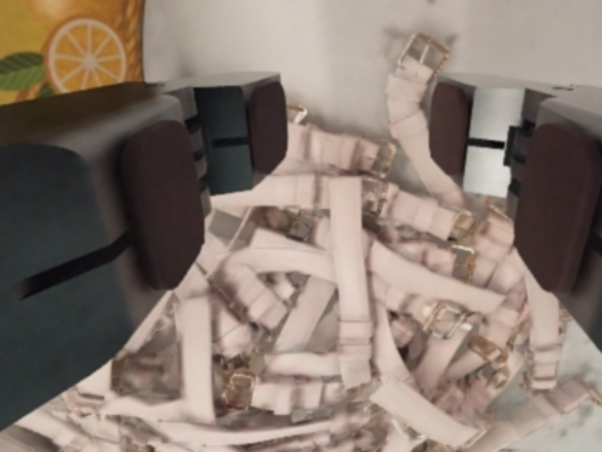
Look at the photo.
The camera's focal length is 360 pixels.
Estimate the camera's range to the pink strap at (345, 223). 22.7 centimetres
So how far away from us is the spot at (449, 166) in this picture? 11.1 centimetres
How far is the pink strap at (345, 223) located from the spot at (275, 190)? 4.9 centimetres
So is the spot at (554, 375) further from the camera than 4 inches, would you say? Yes
